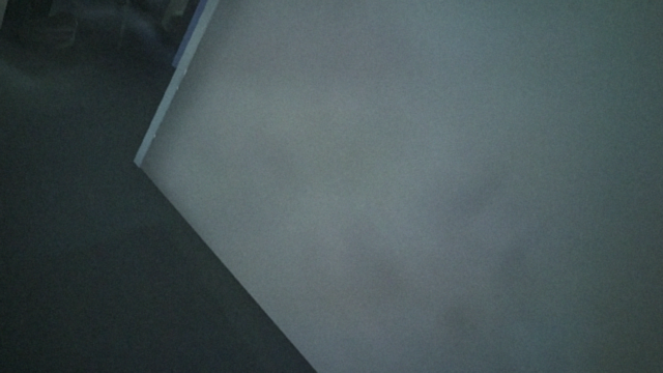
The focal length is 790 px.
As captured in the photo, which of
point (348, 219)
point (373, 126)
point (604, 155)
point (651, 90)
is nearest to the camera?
point (651, 90)

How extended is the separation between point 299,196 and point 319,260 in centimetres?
29.6

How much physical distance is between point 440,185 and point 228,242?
1248 millimetres

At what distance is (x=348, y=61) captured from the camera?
2987mm

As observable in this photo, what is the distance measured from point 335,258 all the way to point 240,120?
72.0cm

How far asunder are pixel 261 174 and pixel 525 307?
1268 millimetres

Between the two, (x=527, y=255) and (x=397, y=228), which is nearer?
(x=527, y=255)

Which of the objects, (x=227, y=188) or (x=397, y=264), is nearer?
(x=397, y=264)

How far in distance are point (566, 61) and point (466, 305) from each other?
3.381 ft

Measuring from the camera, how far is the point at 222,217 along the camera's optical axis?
3721 mm

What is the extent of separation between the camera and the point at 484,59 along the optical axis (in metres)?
2.651

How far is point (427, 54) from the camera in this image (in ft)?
9.102

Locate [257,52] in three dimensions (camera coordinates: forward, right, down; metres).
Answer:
(3.246, -0.303, -0.548)

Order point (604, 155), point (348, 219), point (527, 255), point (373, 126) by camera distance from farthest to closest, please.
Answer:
1. point (348, 219)
2. point (373, 126)
3. point (527, 255)
4. point (604, 155)

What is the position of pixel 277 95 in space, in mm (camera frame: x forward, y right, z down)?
(3261, -223, -372)

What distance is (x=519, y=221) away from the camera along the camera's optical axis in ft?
9.106

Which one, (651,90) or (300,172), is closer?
(651,90)

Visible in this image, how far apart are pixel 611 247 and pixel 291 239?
141.1 cm

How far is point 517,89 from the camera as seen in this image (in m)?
2.615

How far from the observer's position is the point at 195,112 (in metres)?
3.592

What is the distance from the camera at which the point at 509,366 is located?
9.880 feet

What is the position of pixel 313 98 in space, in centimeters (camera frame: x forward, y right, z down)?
(315.1, -7.2, -34.7)

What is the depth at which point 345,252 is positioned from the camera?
10.903ft
